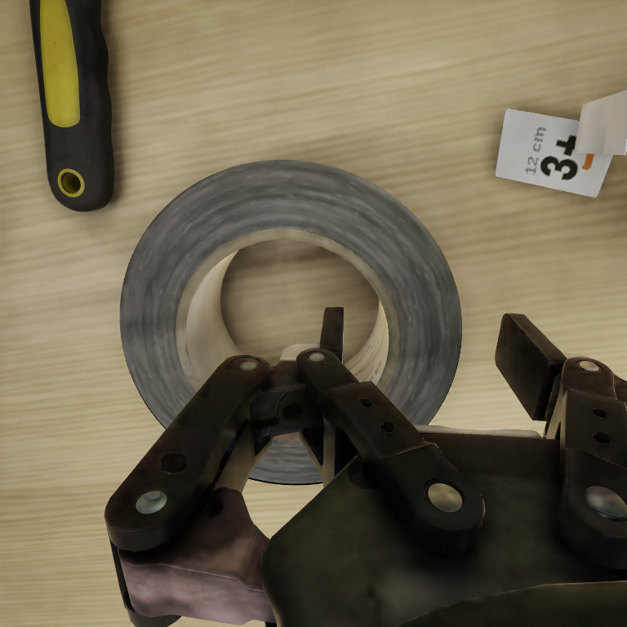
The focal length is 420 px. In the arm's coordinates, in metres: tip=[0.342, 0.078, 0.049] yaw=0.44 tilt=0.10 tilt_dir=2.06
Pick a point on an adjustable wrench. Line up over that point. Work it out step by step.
Adjustable wrench: at (77, 23)
Where the gripper would land: (406, 304)
Offset right in the picture ≈ -0.131 m
Offset up in the picture ≈ 0.109 m
Picture right, in the arm's axes = (cos(yaw), sin(yaw)) = (cos(0.44), sin(0.44)) = (0.905, 0.426)
Picture up, in the arm's axes = (-sin(yaw), cos(yaw)) = (-0.426, 0.905)
Move = offset right · picture right + offset up · picture up = -0.131 · (0.905, 0.426) + 0.109 · (-0.426, 0.905) = (-0.165, 0.043) m
New position = tip + move = (0.342, 0.078) + (-0.165, 0.043) = (0.177, 0.121) m
Distance to move = √((-0.165)² + 0.043²) = 0.171 m
Lined up before moving (within 0.02 m)? 0.171 ≥ 0.02, so no
